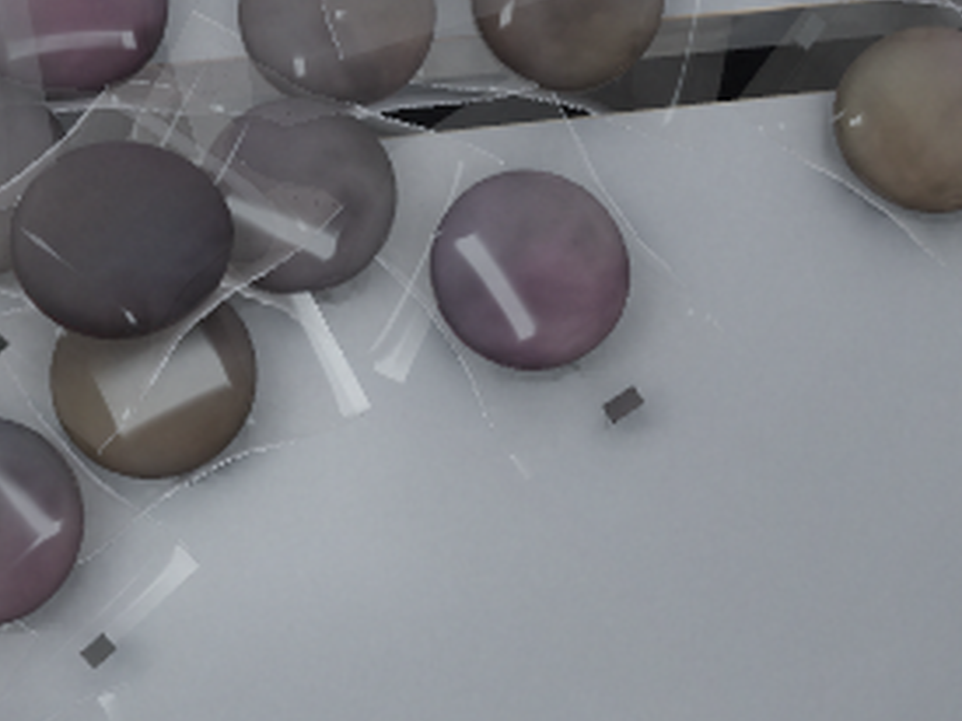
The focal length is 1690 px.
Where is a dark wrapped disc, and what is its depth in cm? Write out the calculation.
Location: (134, 274)
Endpoints: (36, 164), (195, 323)
Apparent span = sqrt((195 - 36)^2 + (323 - 164)^2) = 225 px
Physical span: about 4.8 cm
Depth = focal length * physical span / apparent span = 1690 * 4.8 / 225 = 36.1 cm
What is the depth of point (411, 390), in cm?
39.1
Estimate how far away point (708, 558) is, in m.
0.391
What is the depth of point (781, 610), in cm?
39.0
